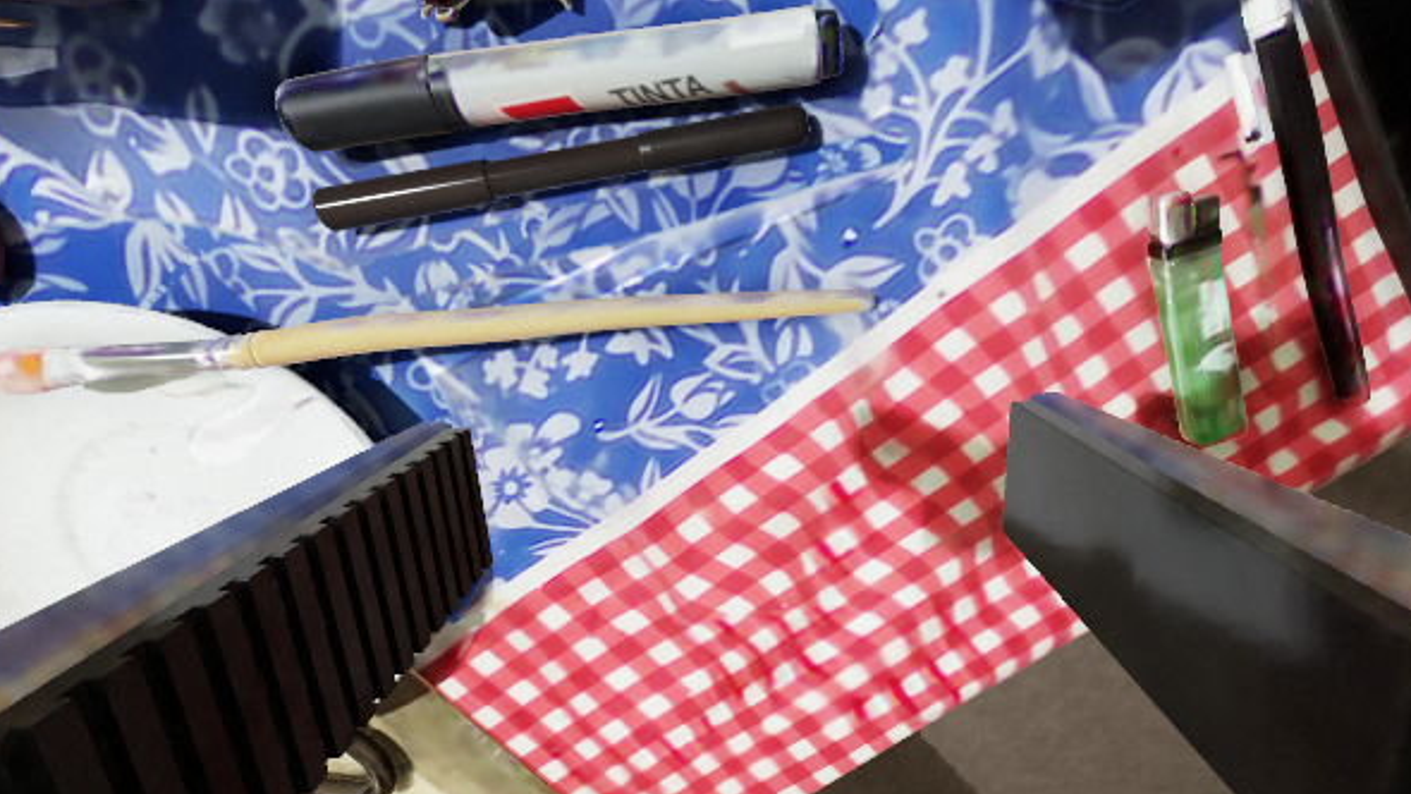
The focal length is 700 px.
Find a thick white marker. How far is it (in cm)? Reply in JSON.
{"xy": [618, 60], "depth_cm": 17.6}
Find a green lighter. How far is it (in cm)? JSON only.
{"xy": [1175, 245], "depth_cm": 20.5}
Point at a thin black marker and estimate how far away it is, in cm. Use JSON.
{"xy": [541, 175], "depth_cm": 19.1}
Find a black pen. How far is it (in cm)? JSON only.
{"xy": [1297, 147], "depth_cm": 20.0}
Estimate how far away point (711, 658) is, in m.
0.263
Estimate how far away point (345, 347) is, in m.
0.191
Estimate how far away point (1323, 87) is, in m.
0.203
